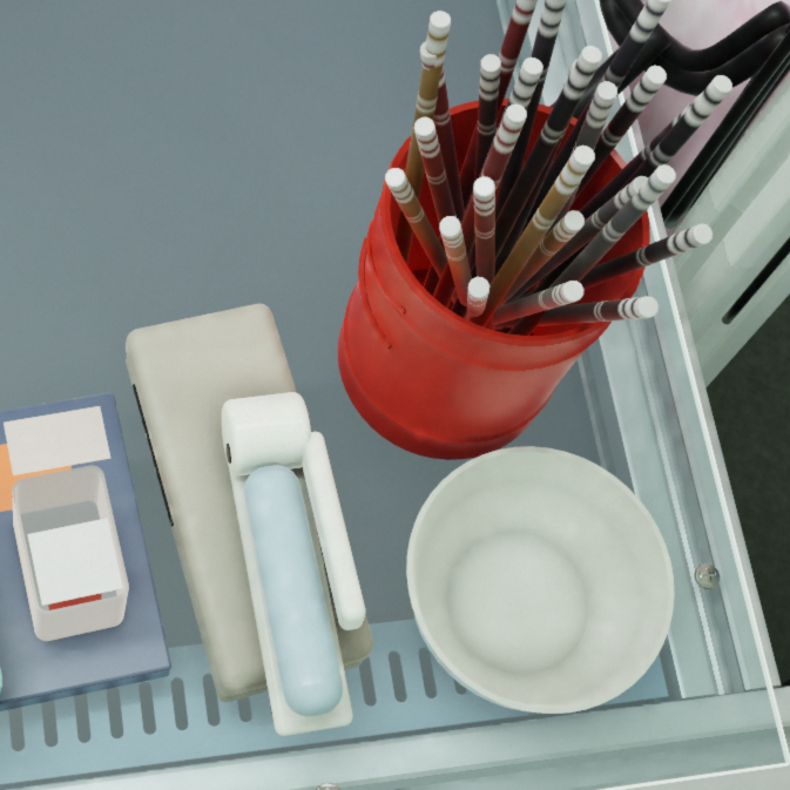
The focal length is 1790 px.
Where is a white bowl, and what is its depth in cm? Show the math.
Position in the image: (547, 606)
Edges: (525, 446), (555, 713)
Apparent size = √((555 − 525)² + (713 − 446)²) = 269 px
True size ≈ 9.3 cm
Distance from the camera = focal length × true size ÷ apparent size = 1790 × 9.3 ÷ 269 = 61.9 cm
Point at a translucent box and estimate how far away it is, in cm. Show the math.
Position in the image: (68, 520)
Edges: (54, 471), (86, 632)
Apparent size = √((86 − 54)² + (632 − 471)²) = 164 px
True size ≈ 5.5 cm
Distance from the camera = focal length × true size ÷ apparent size = 1790 × 5.5 ÷ 164 = 60.0 cm
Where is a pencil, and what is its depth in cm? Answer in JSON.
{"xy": [487, 207], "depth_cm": 49.9}
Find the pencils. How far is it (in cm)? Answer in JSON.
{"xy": [504, 154], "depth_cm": 51.4}
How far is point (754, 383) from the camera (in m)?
1.572
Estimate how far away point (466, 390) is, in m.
0.597
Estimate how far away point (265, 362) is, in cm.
63.6
